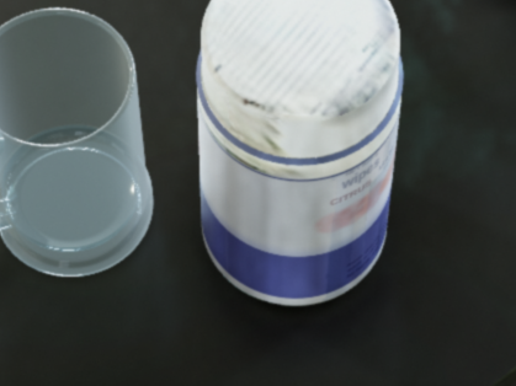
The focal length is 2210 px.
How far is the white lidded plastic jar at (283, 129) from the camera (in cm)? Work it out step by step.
Real size ≈ 10.6 cm
Edge pixels: (198, 129), (397, 129)
Size in pixels = 397 - 198 = 199 px
Depth = focal length * real size / size in pixels = 2210 * 10.6 / 199 = 117.7 cm
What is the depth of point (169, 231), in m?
1.303
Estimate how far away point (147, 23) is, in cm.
138.2
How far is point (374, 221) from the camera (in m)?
1.231
